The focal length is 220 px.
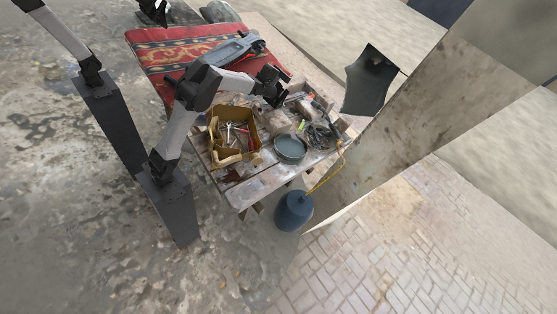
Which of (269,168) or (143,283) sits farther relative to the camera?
(143,283)

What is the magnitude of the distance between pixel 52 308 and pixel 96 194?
2.028 feet

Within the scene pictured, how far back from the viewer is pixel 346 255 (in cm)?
205.5

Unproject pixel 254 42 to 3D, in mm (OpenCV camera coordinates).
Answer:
(-148, -716, 1353)

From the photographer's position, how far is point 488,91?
0.677 m

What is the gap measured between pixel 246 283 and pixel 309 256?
79.1cm

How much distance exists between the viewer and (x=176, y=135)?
663 millimetres

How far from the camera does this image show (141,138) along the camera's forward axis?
1.724m

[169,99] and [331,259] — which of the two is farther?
[331,259]

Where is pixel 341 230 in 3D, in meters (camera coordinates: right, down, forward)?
(0.645, 0.748, 2.195)

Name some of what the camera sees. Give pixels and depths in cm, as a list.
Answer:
- gas cylinder (294, 203): 135.1 cm
- metal bowl (333, 140): 110.7 cm
- dark body panel (368, 92): 118.2 cm

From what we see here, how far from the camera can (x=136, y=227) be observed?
137.7 centimetres

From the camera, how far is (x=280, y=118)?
3.432ft

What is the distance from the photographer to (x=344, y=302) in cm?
181.7

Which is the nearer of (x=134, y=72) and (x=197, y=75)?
(x=197, y=75)

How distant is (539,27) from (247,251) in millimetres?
1590

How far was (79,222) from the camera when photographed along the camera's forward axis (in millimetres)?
1315

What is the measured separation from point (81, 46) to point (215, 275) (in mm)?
1317
